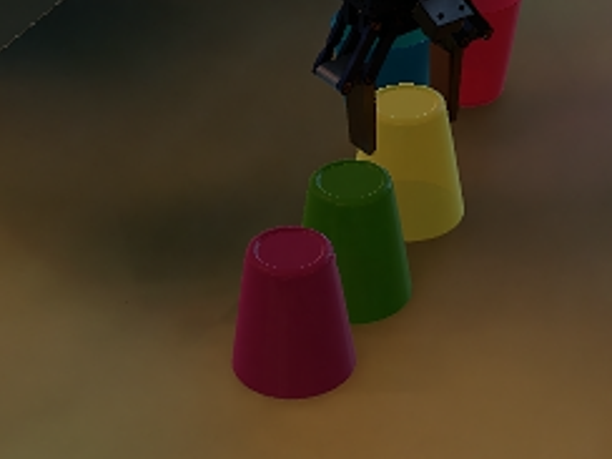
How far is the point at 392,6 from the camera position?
4.094 ft

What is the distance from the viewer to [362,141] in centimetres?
131.1

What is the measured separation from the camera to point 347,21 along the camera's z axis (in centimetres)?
126.9

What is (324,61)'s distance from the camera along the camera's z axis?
4.202ft

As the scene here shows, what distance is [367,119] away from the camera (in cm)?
129.5
